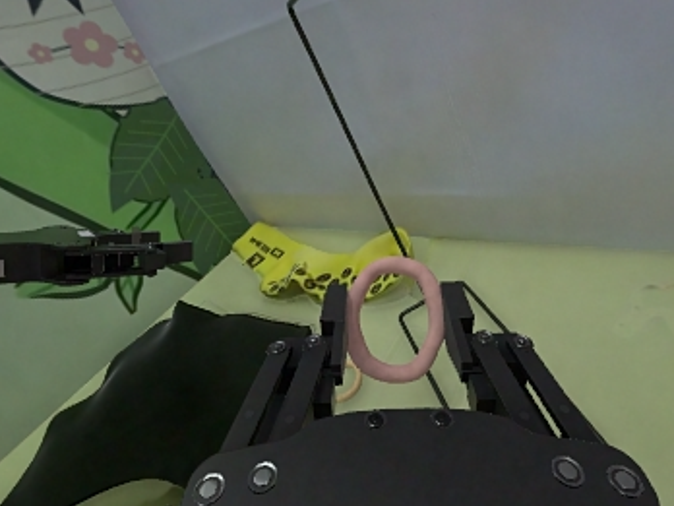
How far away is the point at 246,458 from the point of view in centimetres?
8.8

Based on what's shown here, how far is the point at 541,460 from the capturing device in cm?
8.0

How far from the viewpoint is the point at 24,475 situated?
1.428 feet

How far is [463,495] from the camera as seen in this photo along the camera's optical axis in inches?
3.03

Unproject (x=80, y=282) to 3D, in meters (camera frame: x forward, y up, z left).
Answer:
(0.261, -0.016, 0.156)

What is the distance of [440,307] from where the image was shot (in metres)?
0.138

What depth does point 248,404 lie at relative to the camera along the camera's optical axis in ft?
0.343

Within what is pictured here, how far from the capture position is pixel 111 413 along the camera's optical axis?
427mm

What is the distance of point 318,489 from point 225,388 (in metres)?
0.324

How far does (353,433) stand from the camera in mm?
90

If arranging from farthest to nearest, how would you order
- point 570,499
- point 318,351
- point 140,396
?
point 140,396, point 318,351, point 570,499

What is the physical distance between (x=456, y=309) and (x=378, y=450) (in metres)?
0.057

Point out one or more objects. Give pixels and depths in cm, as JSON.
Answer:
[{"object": "pink ring", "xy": [382, 266], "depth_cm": 14.3}]

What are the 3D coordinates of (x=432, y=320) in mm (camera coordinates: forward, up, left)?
(138, -23, -35)

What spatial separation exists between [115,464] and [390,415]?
0.390 meters

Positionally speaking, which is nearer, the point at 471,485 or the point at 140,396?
the point at 471,485

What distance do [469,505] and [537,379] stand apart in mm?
41

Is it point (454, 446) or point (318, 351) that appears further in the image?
point (318, 351)
